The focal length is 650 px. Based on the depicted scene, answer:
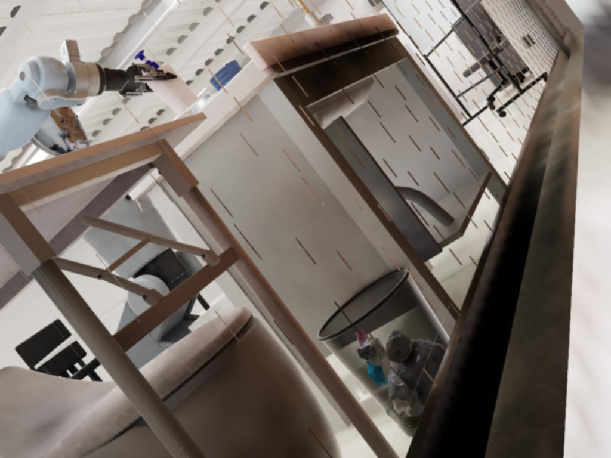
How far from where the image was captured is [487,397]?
3.815 feet

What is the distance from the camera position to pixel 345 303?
4.636ft

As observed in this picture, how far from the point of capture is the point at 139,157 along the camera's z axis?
1.011 metres

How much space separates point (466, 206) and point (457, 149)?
1.256 feet

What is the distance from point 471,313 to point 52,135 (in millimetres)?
1373

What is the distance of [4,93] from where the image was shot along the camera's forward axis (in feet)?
4.477

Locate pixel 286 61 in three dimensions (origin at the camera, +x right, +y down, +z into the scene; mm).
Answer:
(-40, -357, 1380)

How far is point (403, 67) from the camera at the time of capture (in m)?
2.149

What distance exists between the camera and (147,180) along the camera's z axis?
151.3cm

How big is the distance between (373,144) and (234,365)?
1.443 meters

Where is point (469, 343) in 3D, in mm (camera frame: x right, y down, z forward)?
(310, 216, 1227)

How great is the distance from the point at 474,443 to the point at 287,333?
1.150 feet

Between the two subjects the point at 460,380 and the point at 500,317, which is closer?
the point at 460,380

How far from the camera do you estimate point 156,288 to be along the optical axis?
1.942 metres

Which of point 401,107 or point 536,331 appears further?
point 401,107

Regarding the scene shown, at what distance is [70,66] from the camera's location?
1.378m

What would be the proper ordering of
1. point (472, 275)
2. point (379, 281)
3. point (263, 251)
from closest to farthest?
point (379, 281)
point (263, 251)
point (472, 275)
